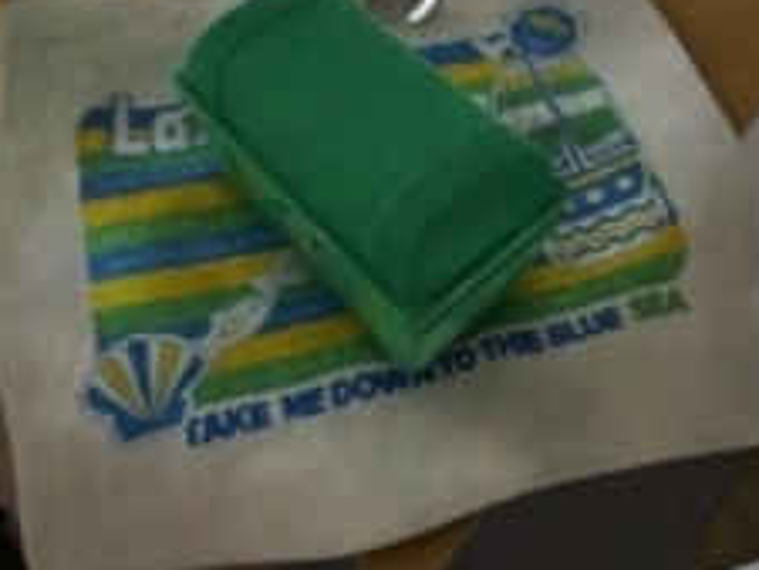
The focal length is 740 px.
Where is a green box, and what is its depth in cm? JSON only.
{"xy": [430, 197], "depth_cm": 22.4}
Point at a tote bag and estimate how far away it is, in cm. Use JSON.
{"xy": [102, 315], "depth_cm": 30.6}
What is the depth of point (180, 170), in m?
0.346
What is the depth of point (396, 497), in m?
0.269
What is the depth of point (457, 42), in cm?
39.8
